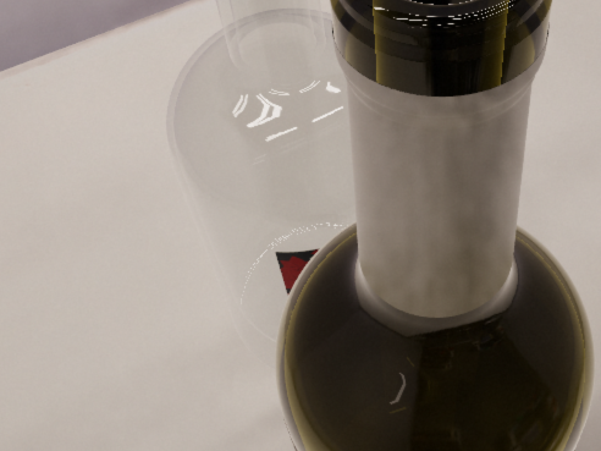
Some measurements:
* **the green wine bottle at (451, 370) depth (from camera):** 15.6cm
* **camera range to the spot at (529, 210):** 42.4cm
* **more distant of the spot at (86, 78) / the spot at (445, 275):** the spot at (86, 78)
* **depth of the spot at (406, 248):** 13.2cm
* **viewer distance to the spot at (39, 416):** 39.5cm
